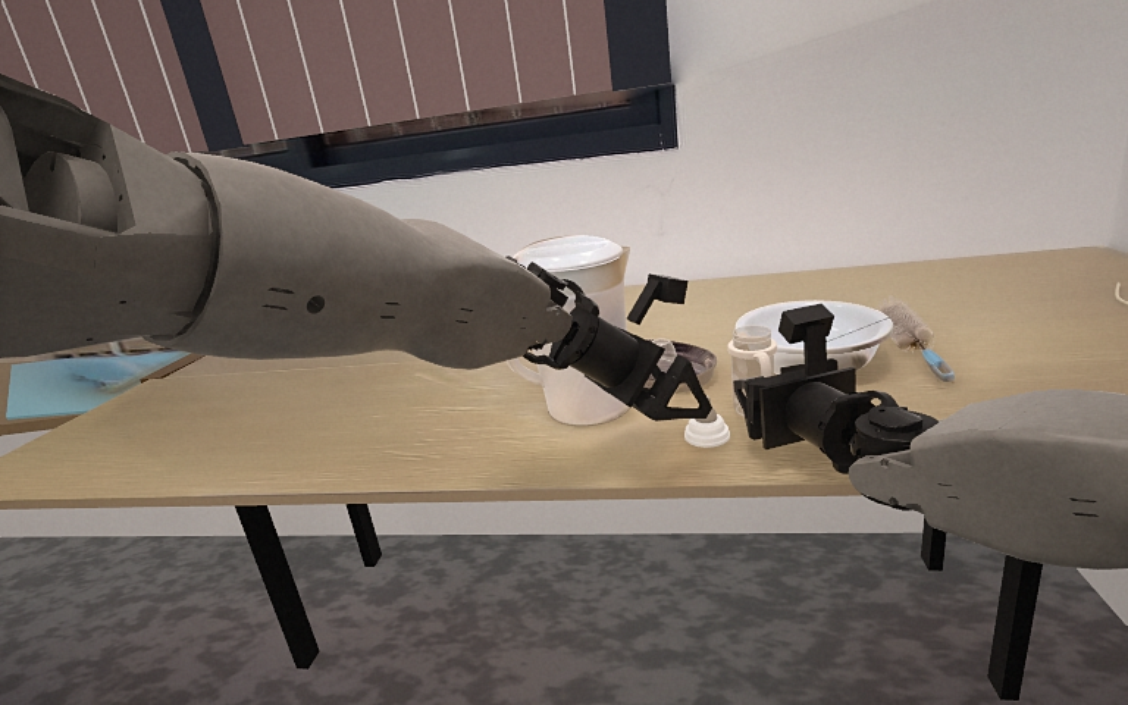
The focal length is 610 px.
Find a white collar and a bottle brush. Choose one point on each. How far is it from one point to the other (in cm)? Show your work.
White collar: at (720, 431), depth: about 68.2 cm
Bottle brush: at (905, 320), depth: about 86.0 cm
Difference in the image plane: about 33.5 cm
Depth difference = 86.0 - 68.2 = 17.8 cm
Total distance = sqrt(difference in the image plane^2 + depth difference^2) = sqrt(33.5^2 + 17.8^2) = 37.9 cm
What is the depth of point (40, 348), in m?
0.255
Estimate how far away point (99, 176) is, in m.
0.252
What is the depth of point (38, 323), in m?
0.241
